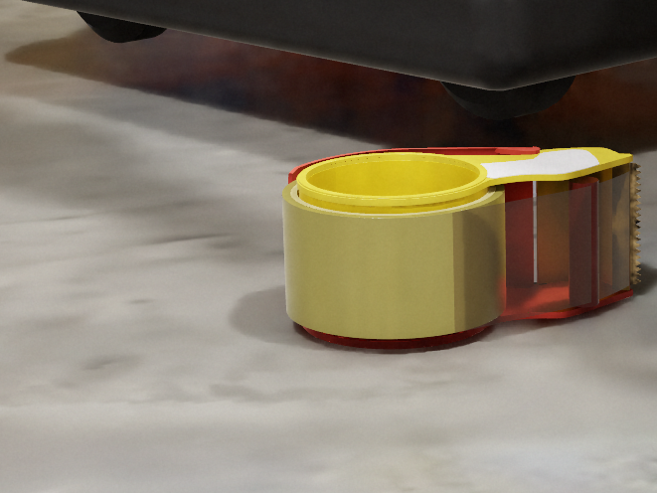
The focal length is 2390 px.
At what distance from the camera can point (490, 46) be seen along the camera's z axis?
3.677 ft

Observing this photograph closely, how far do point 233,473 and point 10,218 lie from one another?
0.370 meters

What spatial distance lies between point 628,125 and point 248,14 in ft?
0.704

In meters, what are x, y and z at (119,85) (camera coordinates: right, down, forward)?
(-0.125, -0.096, 1.434)

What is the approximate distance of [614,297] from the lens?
0.969 metres

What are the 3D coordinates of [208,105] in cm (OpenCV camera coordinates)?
(-6.9, -8.1, 137.1)

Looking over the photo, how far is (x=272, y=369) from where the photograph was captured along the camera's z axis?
35.62 inches

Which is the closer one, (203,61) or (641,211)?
(641,211)

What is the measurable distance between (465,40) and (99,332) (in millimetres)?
266

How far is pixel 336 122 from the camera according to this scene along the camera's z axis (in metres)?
1.317

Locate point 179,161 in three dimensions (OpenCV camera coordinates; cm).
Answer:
(-7.7, -4.4, 123.9)

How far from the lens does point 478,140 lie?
49.74 inches

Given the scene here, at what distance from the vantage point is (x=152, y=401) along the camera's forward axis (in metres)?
0.874

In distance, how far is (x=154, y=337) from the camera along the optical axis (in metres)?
0.948

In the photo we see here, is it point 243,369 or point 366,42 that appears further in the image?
point 366,42

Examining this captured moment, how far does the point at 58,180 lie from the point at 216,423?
385 mm

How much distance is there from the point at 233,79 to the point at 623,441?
0.668m

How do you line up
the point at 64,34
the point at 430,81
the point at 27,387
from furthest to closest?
the point at 64,34 > the point at 430,81 > the point at 27,387

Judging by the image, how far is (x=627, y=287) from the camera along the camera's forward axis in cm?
97.6

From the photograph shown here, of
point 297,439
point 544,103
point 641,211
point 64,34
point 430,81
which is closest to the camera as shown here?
point 297,439

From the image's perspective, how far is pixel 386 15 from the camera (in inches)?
45.89

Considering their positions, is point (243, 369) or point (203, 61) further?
point (203, 61)

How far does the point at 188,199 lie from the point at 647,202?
22.2 cm
